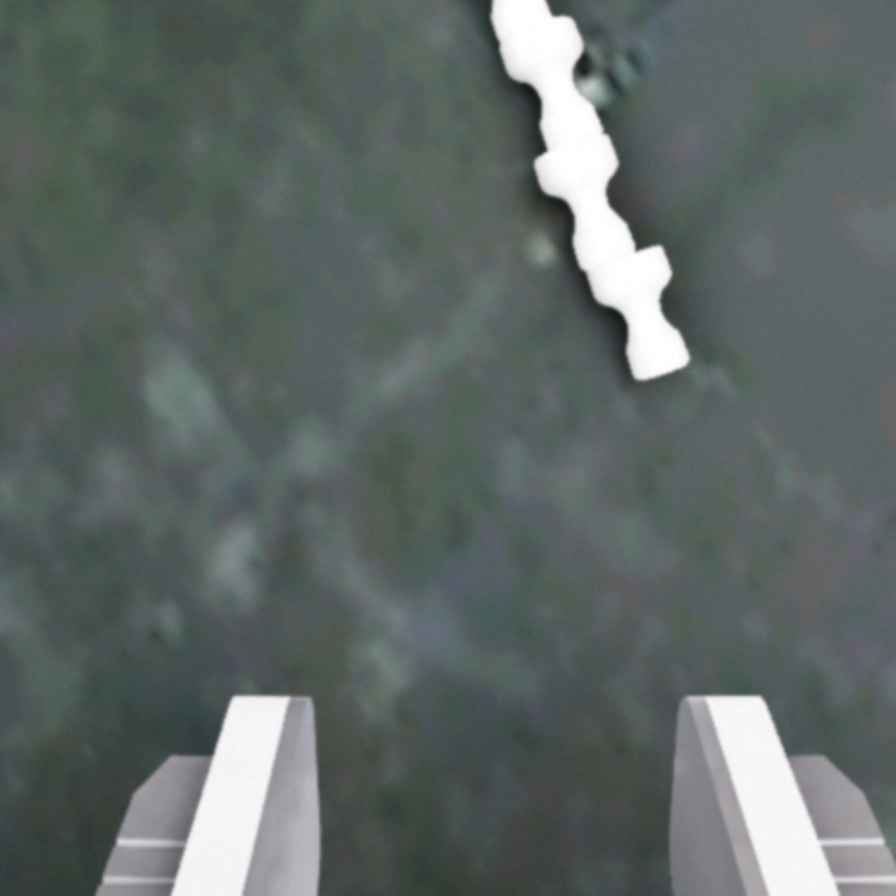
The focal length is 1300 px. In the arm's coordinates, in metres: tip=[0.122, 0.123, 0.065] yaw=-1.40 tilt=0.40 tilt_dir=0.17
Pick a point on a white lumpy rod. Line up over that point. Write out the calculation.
White lumpy rod: at (518, 21)
Spot straight below the gripper: (485, 681)
Offset right in the picture ≈ 0.005 m
Offset up in the picture ≈ 0.086 m
Picture right, in the arm's axes = (cos(yaw), sin(yaw)) = (cos(-1.40), sin(-1.40)) = (0.170, -0.985)
Picture up, in the arm's axes = (-sin(yaw), cos(yaw)) = (0.985, 0.170)
Move = offset right * picture right + offset up * picture up = 0.005 * (0.170, -0.985) + 0.086 * (0.985, 0.170) = (0.086, 0.010) m
Goal = tip + move = (0.122, 0.123) + (0.086, 0.010) = (0.208, 0.133) m
Length of the move = sqrt(0.086^2 + 0.010^2) = 0.087 m
Lined up to begin with (within 0.02 m)? 0.087 >= 0.02, so no
